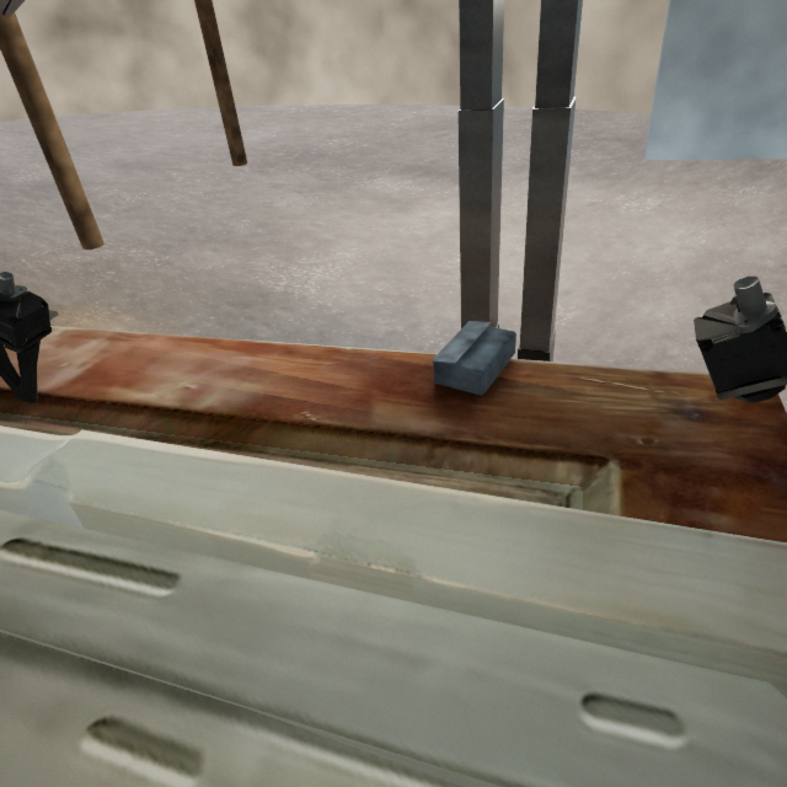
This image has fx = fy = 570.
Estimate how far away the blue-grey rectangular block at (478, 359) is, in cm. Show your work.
Real span ~ 5.7 cm
Edges: (451, 339), (497, 374)
Apparent span = sqrt((497 - 451)**2 + (374 - 339)**2) = 58 px
Depth = focal length * real span / apparent span = 570 * 5.7 / 58 = 56.0 cm
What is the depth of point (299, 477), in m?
0.365
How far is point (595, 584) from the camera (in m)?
0.281
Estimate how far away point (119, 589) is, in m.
0.306
